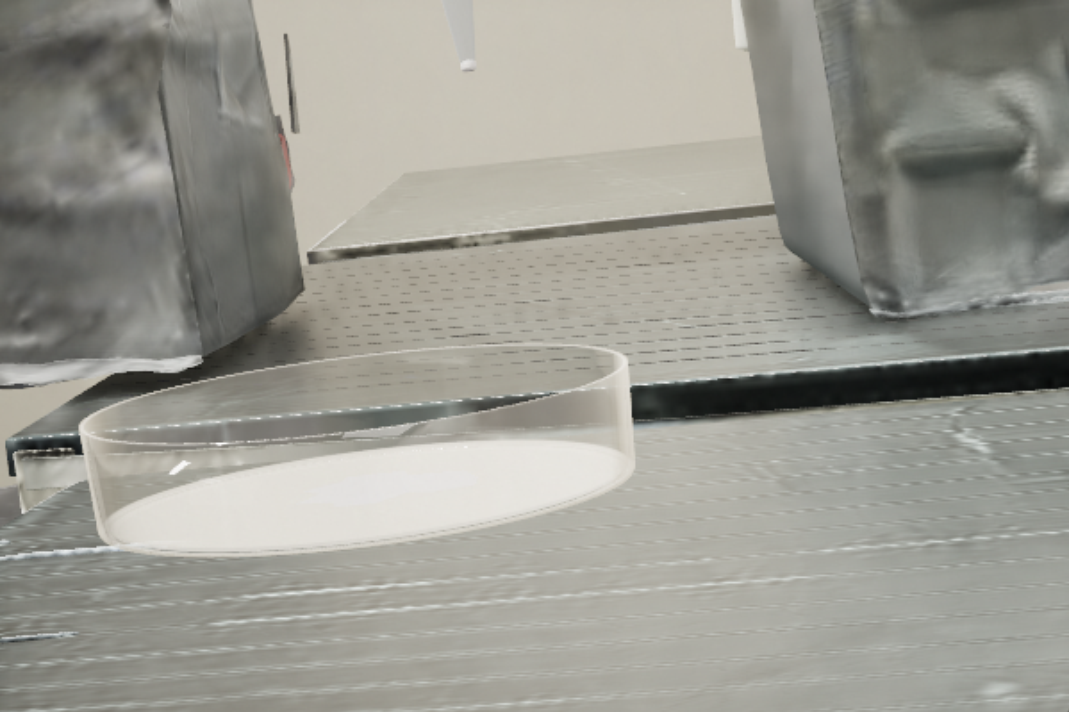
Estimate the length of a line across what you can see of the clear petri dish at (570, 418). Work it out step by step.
Physical size ≈ 8.7 cm
Opposite edges: (89, 485), (631, 417)
Apparent size = √((631 − 89)² + (485 − 417)²) = 546 px
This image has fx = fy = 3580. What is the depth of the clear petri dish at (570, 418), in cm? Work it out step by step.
Depth = focal length × physical size / apparent size = 3580 × 8.7 / 546 = 57.0 cm
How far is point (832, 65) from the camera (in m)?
0.751
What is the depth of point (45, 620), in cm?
52.4
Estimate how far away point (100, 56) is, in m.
0.777
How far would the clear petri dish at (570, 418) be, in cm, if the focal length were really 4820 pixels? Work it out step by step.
Depth = focal length × physical size / apparent size = 4820 × 8.7 / 546 = 76.8 cm
